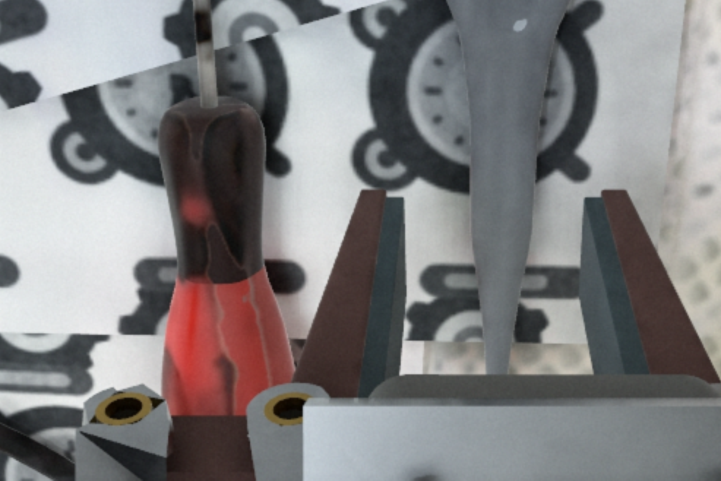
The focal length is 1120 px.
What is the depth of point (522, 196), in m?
0.22
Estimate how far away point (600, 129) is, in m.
0.22
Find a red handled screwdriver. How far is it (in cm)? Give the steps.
Position in the image: (227, 274)
Endpoints: (159, 156), (265, 155)
Size in the image = √((265 - 159)² + (156 - 155)²) = 106 px
Real size ≈ 1.9 cm
Depth = focal length · real size / size in the image = 1120 · 1.9 / 106 = 20.1 cm
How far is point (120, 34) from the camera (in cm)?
20.5
